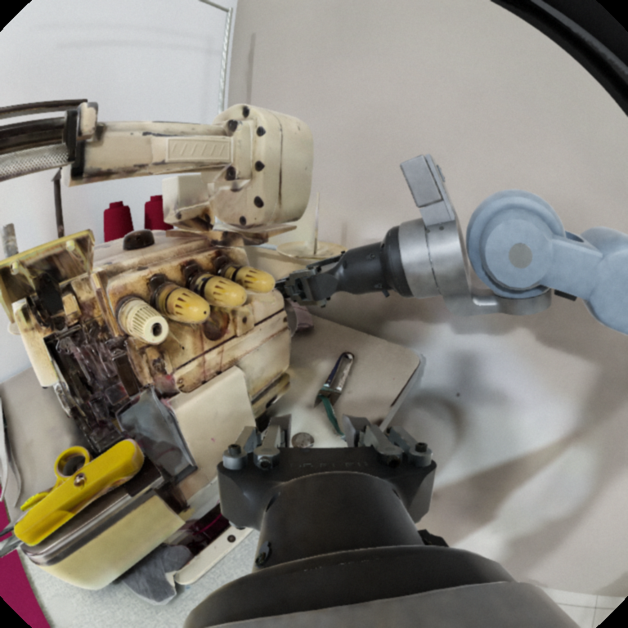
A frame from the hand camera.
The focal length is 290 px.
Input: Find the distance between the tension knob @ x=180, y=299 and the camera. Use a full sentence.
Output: Judging by eye, the tension knob @ x=180, y=299 is 152 millimetres from the camera.
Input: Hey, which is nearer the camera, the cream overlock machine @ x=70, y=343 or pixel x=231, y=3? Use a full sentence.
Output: The nearer to the camera, of the cream overlock machine @ x=70, y=343 and pixel x=231, y=3, is the cream overlock machine @ x=70, y=343.
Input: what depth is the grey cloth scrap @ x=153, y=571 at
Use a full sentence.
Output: The estimated depth of the grey cloth scrap @ x=153, y=571 from the camera is 124 millimetres.
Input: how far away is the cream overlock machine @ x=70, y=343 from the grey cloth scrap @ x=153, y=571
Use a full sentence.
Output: Going straight from the grey cloth scrap @ x=153, y=571 to the cream overlock machine @ x=70, y=343 covers 166 millimetres.
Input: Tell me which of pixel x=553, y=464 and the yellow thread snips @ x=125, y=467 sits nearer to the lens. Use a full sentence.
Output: Depth-wise, of pixel x=553, y=464 and the yellow thread snips @ x=125, y=467, the nearer is the yellow thread snips @ x=125, y=467.
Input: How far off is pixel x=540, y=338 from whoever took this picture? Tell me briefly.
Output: The camera depth at pixel x=540, y=338 is 337 millimetres.
